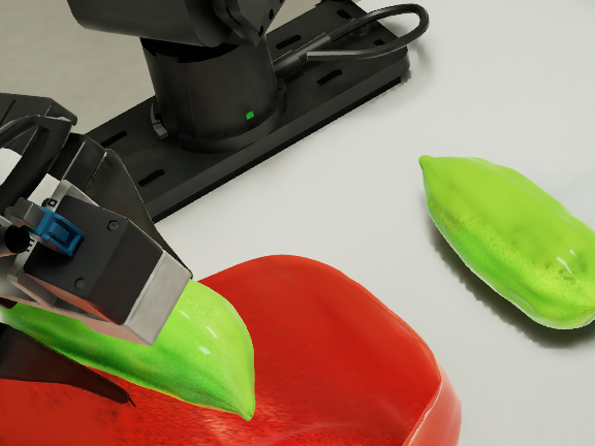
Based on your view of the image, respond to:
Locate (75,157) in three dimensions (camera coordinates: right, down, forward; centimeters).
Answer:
(-8.0, -2.4, 67.9)

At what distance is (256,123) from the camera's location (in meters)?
0.960

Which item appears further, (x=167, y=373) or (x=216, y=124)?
(x=216, y=124)

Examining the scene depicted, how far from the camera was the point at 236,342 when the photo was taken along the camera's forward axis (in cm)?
69.7

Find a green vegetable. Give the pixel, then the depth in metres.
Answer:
[521,214], 0.853 metres

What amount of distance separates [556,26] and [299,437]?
30.1 centimetres

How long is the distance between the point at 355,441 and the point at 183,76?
0.698 ft

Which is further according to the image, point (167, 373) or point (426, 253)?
point (426, 253)

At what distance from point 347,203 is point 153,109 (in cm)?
11.7

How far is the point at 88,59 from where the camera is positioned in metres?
2.268

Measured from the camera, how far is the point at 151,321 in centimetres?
62.5

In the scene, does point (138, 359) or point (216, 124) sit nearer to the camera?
point (138, 359)

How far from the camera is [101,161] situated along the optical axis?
0.687m

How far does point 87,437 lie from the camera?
82.4 cm

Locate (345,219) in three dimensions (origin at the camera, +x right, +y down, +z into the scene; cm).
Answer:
(2.4, -0.2, 93.8)

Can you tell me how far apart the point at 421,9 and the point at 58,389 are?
11.96 inches

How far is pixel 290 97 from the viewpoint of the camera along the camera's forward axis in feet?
3.226

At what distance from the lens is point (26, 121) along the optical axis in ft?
1.941
